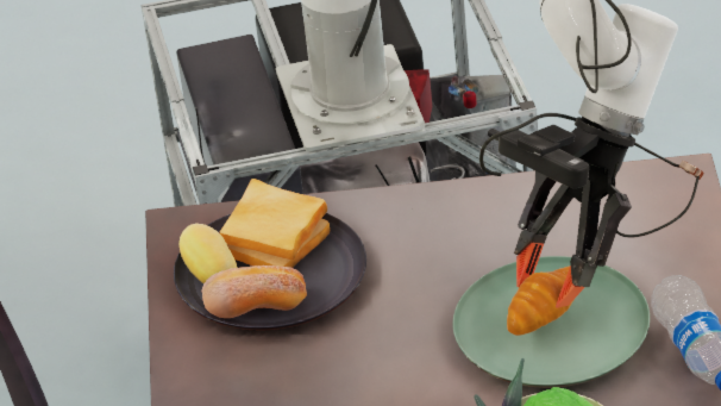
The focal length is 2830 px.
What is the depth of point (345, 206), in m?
3.994
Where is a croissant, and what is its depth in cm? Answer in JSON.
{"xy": [534, 313], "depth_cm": 371.9}
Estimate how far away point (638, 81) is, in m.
3.655
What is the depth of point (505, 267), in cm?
385.2
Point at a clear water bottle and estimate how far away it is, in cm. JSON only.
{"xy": [707, 347], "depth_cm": 365.6}
